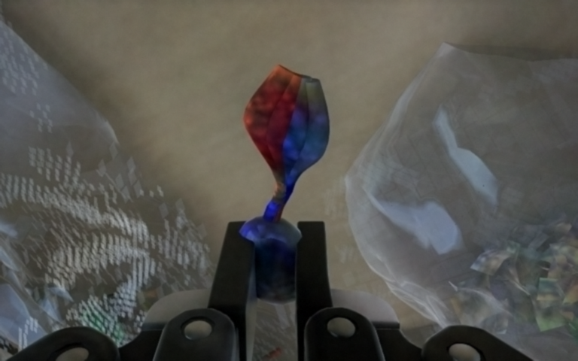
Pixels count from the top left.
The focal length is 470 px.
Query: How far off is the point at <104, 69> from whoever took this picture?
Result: I'd estimate 16.1 centimetres.
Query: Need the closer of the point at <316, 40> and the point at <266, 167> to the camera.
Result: The point at <316, 40>, by the look of it.
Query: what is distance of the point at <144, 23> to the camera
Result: 15.2 centimetres.
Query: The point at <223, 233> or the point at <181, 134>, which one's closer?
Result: The point at <181, 134> is the nearer one.
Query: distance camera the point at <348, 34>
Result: Depth: 15.4 centimetres.
